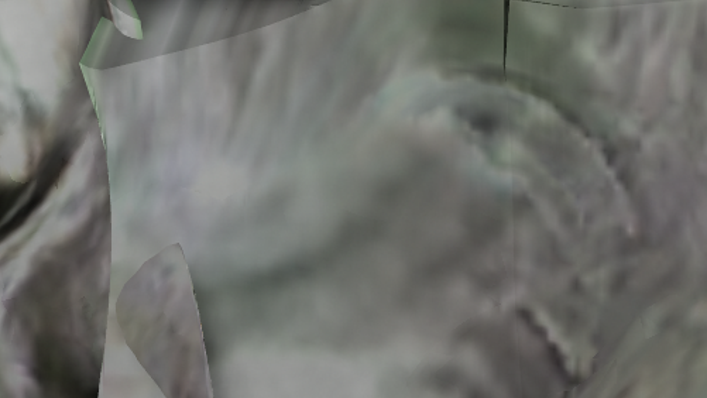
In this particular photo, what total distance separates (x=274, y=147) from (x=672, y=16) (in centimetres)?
3.9

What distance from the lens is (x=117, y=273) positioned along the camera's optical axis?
0.155 m

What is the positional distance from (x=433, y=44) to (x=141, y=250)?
0.108 feet

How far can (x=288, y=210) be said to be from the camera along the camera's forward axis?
15.4 centimetres

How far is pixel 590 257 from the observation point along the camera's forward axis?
0.157 metres

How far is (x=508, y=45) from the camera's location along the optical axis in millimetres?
158

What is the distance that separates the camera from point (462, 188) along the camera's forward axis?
0.156 meters

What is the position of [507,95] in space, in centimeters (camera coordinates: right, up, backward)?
(1.5, 1.0, -15.8)

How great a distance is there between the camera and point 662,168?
156 millimetres

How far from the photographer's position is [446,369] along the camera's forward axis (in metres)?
0.153

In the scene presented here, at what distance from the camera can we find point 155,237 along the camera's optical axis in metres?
0.155

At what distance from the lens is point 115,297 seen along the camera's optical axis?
0.505 ft

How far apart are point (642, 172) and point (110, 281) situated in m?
0.051

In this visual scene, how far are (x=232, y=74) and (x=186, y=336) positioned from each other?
0.96 inches

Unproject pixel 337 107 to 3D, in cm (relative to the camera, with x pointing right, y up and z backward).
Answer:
(-0.1, 0.8, -15.4)

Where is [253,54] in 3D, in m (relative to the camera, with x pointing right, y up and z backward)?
(-0.009, 0.013, -0.153)

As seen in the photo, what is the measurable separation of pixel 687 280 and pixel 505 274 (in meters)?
0.017
